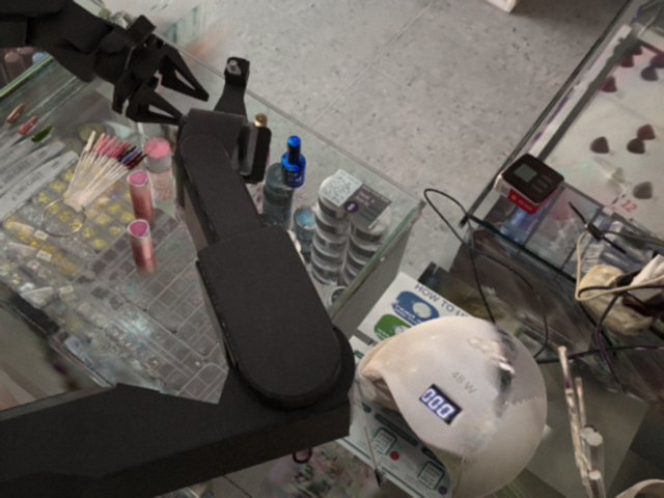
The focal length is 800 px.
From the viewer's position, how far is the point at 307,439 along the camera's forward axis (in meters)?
0.65

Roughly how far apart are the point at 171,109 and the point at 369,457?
1.689ft

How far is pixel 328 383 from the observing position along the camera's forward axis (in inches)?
24.16

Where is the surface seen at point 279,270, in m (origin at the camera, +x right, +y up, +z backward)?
(-0.044, -0.018, -0.673)

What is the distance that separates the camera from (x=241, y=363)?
0.62 meters

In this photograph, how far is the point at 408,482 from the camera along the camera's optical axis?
890 millimetres

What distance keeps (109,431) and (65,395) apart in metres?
0.06

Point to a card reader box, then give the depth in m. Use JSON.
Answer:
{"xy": [525, 172], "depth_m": 1.096}

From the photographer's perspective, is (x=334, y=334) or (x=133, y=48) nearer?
(x=334, y=334)

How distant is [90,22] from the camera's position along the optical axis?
1.06 m

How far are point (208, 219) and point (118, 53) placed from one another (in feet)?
1.39

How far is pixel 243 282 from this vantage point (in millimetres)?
665

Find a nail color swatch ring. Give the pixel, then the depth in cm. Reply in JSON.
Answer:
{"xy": [80, 197], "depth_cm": 103.1}

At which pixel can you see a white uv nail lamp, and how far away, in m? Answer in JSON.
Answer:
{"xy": [476, 410], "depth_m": 0.839}

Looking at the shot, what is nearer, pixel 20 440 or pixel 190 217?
pixel 20 440

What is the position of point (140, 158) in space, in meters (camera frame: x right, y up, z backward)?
(-0.258, 0.122, -1.075)

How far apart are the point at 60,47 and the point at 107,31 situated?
0.223 ft

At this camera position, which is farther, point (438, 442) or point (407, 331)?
point (407, 331)

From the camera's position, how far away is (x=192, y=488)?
3.659 ft

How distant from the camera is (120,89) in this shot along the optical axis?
1033mm
